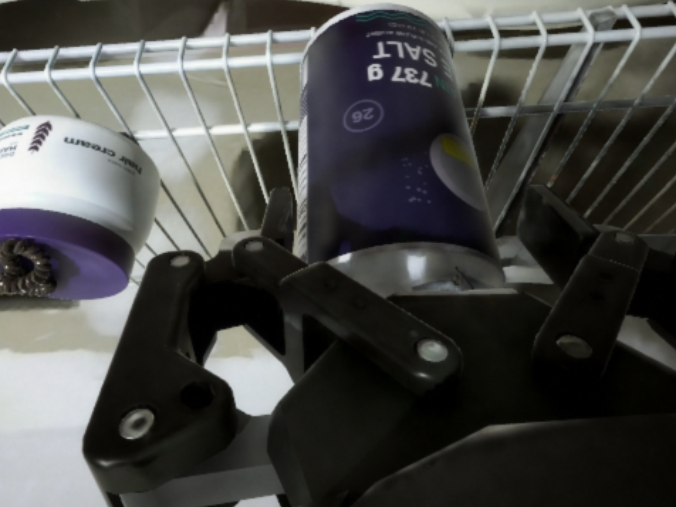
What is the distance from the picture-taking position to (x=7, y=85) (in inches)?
9.72

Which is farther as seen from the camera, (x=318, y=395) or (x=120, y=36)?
(x=120, y=36)

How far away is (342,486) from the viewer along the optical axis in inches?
2.60

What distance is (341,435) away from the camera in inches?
2.88

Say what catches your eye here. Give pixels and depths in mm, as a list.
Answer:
- coiled hair ties [6, 280]: 247 mm
- white container [67, 178]: 247 mm

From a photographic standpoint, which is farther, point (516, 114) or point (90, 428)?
point (516, 114)

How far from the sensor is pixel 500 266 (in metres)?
0.166

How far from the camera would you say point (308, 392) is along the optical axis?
8.0cm

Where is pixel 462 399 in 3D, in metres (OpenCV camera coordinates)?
(0.022, 0.025, 0.079)

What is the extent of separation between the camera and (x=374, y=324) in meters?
0.085

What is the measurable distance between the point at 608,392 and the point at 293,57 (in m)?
0.223

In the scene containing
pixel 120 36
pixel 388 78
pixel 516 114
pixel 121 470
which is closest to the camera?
pixel 121 470

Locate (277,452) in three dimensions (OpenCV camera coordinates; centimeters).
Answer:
(-1.0, 3.2, 7.5)

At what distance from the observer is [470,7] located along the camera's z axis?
1.280ft

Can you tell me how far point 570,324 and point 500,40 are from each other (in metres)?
0.208

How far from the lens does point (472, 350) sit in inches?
3.51

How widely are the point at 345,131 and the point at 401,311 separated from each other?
0.110 meters

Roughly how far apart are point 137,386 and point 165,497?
0.018 metres
